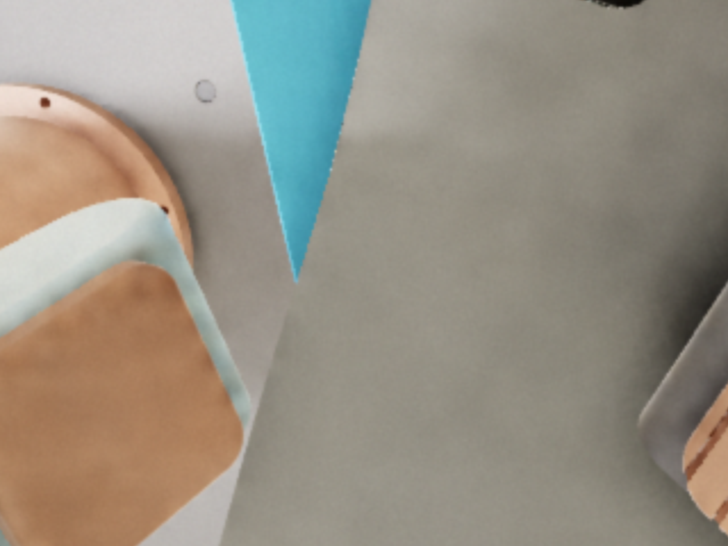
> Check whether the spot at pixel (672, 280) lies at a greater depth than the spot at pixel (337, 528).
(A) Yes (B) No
(B)
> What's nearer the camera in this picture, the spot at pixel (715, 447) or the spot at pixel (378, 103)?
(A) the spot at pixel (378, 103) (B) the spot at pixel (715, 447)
(B)
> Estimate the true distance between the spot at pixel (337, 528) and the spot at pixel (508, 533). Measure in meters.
0.020 meters.
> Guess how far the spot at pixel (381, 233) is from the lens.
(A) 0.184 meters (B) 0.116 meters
(B)
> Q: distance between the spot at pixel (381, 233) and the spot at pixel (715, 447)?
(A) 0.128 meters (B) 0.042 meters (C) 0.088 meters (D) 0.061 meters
(B)
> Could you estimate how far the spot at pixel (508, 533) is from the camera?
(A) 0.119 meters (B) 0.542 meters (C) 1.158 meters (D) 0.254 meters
(A)
